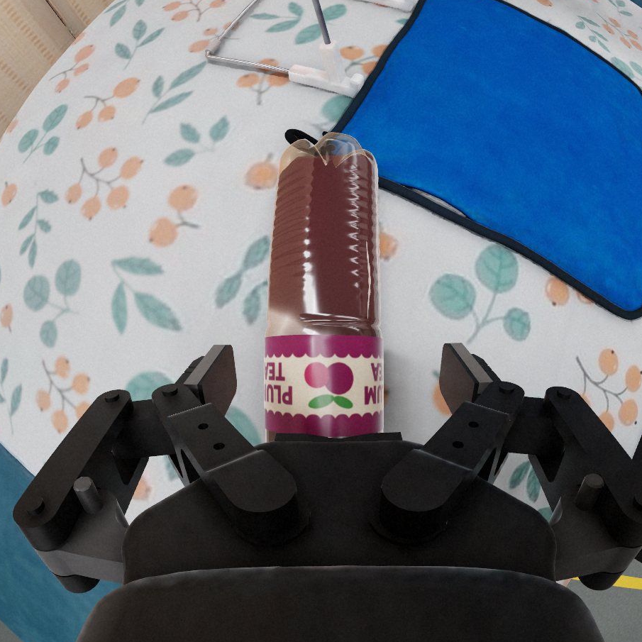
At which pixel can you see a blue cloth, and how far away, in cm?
(510, 162), 23.4 cm

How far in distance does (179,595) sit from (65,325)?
0.938 feet

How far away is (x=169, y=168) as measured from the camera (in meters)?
0.251

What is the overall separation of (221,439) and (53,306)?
259 millimetres

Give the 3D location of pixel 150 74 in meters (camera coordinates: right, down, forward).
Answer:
(-0.165, -0.234, 0.267)

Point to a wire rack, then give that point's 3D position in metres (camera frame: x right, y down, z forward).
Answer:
[347, 84], at (0.019, -0.180, 0.238)

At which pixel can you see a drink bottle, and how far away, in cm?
(329, 255), 17.0 cm

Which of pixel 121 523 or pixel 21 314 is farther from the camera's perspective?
pixel 21 314

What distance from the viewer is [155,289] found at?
0.238 m

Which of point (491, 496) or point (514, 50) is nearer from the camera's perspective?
point (491, 496)

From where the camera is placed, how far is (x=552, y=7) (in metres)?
0.262

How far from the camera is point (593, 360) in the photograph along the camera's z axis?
8.41 inches

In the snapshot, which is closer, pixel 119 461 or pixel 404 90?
pixel 119 461

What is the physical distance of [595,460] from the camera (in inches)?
2.49

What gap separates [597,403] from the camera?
209 mm

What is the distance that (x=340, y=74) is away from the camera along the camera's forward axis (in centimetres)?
23.2

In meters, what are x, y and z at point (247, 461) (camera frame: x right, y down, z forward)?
(-0.014, 0.026, 0.064)

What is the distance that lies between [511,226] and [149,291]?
0.259 meters

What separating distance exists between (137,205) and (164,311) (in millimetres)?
89

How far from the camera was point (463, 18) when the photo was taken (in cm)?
25.5
